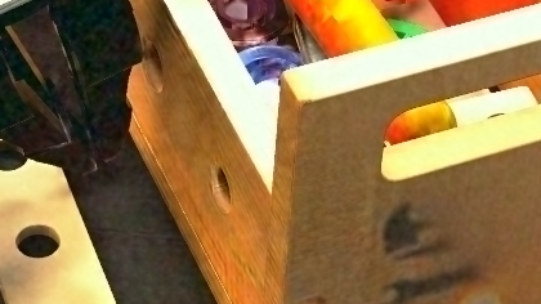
pixel (x=381, y=85) or pixel (x=168, y=27) farther away: pixel (x=168, y=27)
pixel (x=215, y=123) camera distance (centimeters): 63.4
range to the flat wooden strip at (x=81, y=300) (centimeters): 66.1
